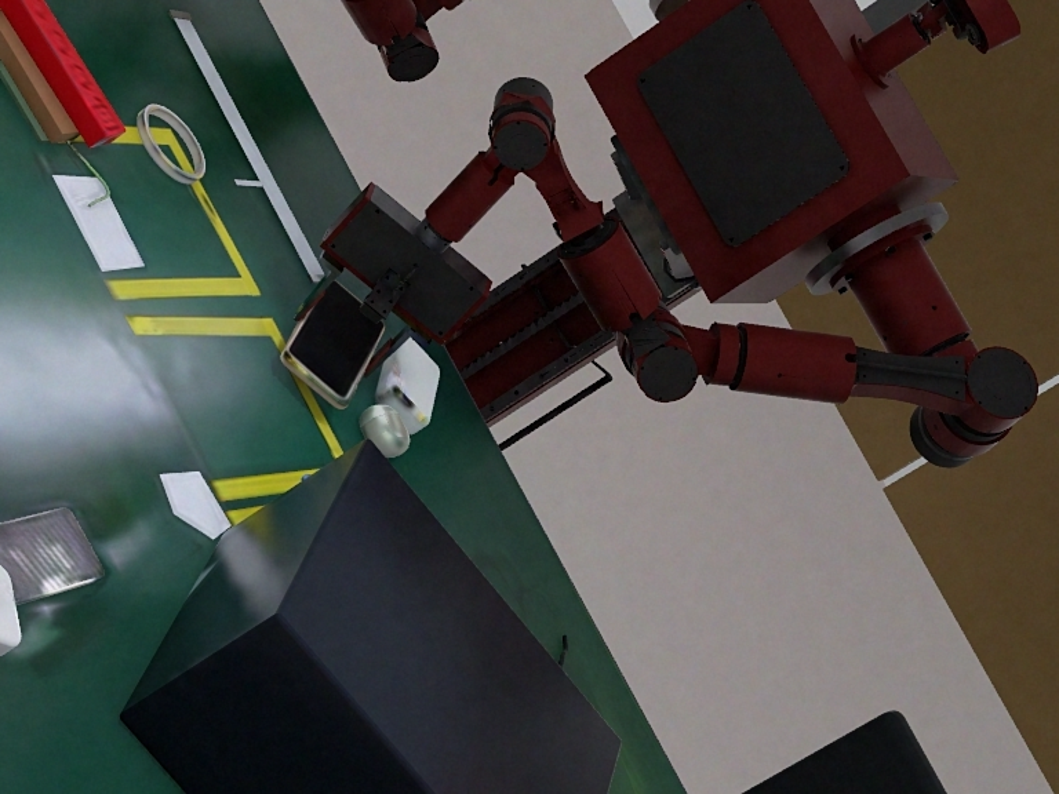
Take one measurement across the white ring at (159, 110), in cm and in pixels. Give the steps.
Physical size ≈ 9.0 cm
Edges: (144, 108), (198, 180)
Apparent size = sqrt((198 - 144)^2 + (180 - 108)^2) = 90 px
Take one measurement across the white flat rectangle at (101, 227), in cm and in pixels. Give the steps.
Physical size ≈ 10.3 cm
Edges: (75, 176), (123, 268)
Apparent size = sqrt((123 - 75)^2 + (268 - 176)^2) = 104 px
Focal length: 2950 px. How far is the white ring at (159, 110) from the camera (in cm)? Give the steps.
Distance = focal length * physical size / apparent size = 2950 * 9.0 / 90 = 295.0 cm
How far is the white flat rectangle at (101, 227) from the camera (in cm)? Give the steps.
Distance = focal length * physical size / apparent size = 2950 * 10.3 / 104 = 292.2 cm
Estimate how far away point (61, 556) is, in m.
2.457
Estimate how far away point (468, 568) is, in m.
2.653
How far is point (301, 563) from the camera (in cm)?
242.3
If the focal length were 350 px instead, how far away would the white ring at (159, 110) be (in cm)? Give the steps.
Distance = focal length * physical size / apparent size = 350 * 9.0 / 90 = 35.0 cm
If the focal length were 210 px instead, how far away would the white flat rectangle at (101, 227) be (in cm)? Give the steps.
Distance = focal length * physical size / apparent size = 210 * 10.3 / 104 = 20.8 cm
